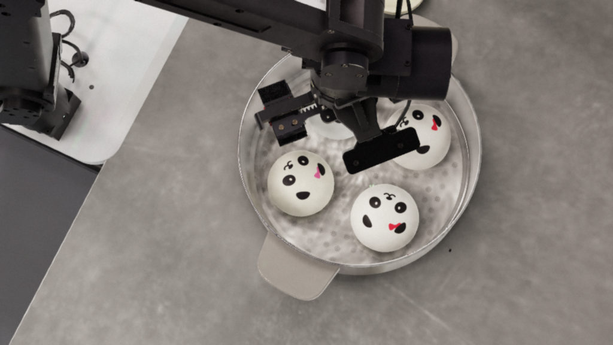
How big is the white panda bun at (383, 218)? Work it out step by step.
Actual size ≈ 6.9 cm
Edge pixels: (360, 241), (408, 194)
Apparent size = √((408 − 360)² + (241 − 194)²) = 67 px
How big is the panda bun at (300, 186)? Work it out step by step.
Actual size ≈ 6.8 cm
Edge pixels: (300, 150), (300, 216)
Apparent size = 216 − 150 = 66 px
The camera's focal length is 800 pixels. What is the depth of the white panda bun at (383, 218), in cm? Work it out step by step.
Distance = focal length × actual size ÷ apparent size = 800 × 6.9 ÷ 67 = 82.4 cm
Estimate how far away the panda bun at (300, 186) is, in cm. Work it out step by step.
Distance = focal length × actual size ÷ apparent size = 800 × 6.8 ÷ 66 = 82.4 cm
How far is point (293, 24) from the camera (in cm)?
55.5
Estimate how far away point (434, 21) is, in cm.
90.2
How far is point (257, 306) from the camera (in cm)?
83.8
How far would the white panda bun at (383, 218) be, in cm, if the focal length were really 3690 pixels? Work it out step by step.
Distance = focal length × actual size ÷ apparent size = 3690 × 6.9 ÷ 67 = 380.0 cm
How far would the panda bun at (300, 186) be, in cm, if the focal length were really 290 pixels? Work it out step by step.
Distance = focal length × actual size ÷ apparent size = 290 × 6.8 ÷ 66 = 29.9 cm
